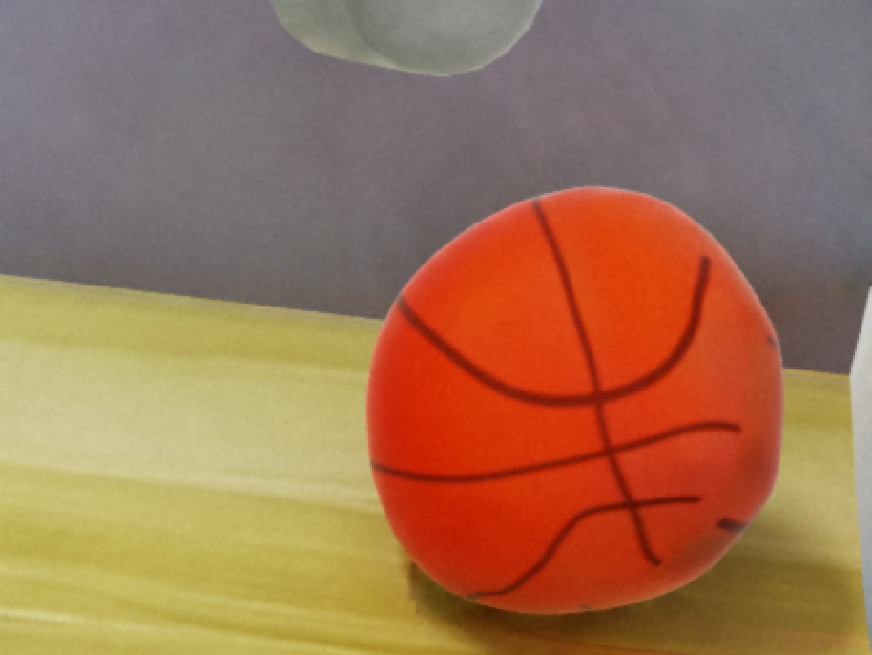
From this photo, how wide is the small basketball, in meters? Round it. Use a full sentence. Edge to edge, the small basketball spans 0.11 m.
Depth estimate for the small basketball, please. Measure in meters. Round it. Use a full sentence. The camera sees the small basketball at a depth of 1.19 m.
